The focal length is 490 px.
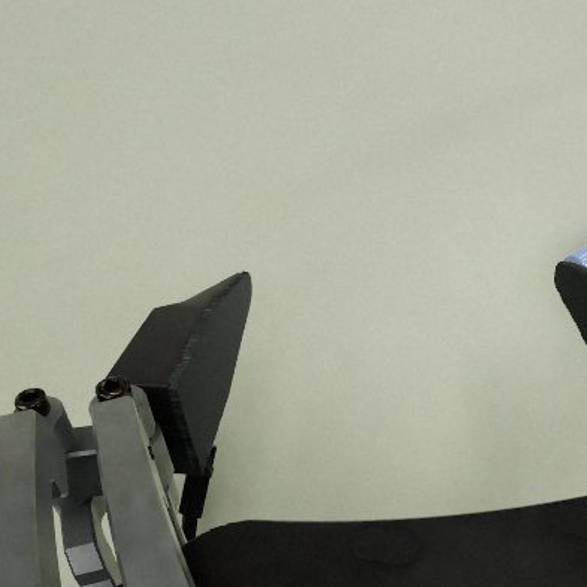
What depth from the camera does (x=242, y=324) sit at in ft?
0.392

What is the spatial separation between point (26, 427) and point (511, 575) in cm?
5.5

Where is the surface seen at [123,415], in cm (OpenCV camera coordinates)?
(-2.0, 1.5, 5.5)

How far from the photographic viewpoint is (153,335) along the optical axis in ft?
0.290

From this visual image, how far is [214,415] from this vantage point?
9.3 cm

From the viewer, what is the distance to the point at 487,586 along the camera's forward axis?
0.122 ft

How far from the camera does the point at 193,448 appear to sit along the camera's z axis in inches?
3.16

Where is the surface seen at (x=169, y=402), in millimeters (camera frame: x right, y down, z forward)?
(-20, 17, 75)

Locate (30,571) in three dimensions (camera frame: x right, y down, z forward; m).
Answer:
(-0.024, 0.025, 0.035)

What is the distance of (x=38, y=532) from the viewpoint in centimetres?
4.0

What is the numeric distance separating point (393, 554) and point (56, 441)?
0.156 feet

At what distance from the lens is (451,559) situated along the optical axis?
41 millimetres

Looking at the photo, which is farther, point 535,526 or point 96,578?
point 96,578

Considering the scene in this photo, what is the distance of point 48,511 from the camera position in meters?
0.046

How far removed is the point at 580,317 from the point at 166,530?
0.105 metres

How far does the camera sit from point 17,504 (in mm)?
42
